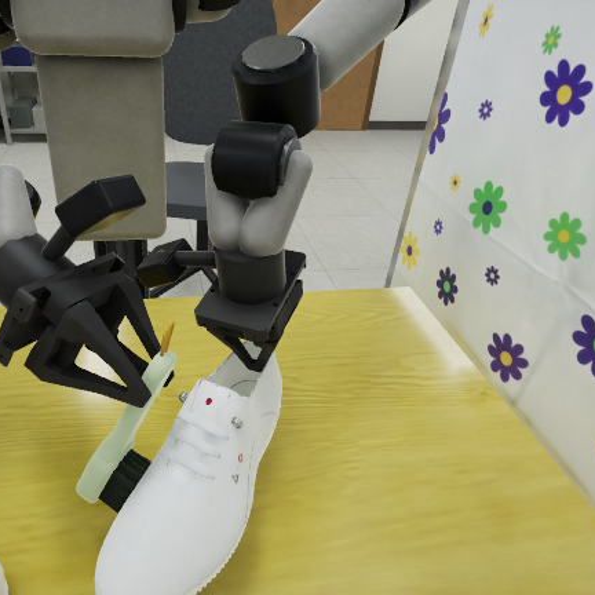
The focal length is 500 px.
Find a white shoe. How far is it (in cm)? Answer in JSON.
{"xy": [199, 489], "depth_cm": 37.1}
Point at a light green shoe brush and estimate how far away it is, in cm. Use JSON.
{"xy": [115, 485], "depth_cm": 38.7}
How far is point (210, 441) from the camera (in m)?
0.39
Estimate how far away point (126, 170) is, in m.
0.75
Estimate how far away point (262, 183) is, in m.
0.36
